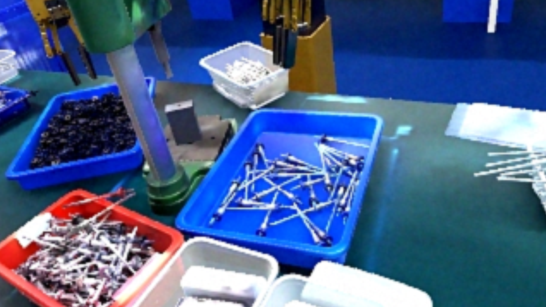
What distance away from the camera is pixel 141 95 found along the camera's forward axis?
1.934 feet

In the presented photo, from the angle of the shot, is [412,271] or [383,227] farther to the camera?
[383,227]

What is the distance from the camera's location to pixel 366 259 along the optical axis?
561 mm

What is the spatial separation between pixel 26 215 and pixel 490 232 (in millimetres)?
682

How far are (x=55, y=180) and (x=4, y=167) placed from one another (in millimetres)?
162

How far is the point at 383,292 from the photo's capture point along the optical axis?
47.9cm

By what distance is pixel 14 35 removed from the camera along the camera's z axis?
5.973ft

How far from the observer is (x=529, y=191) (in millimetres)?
608

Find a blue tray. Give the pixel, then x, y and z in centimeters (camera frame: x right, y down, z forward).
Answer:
(205, 203), at (-9.6, 7.0, 65.6)

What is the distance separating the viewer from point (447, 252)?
55.0 centimetres

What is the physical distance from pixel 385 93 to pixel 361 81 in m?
0.192

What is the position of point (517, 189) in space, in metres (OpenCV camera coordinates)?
(0.327, 0.048, 0.614)

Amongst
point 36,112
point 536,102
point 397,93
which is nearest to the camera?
point 36,112

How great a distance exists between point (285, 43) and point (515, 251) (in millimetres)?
436

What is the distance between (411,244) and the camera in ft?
1.866

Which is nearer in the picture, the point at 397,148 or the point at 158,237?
the point at 158,237

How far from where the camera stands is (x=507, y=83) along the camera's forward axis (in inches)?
88.21

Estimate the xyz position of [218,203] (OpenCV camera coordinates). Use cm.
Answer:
(-8.0, 7.3, 68.5)

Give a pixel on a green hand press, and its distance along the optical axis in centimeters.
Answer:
(107, 4), 50.8 centimeters
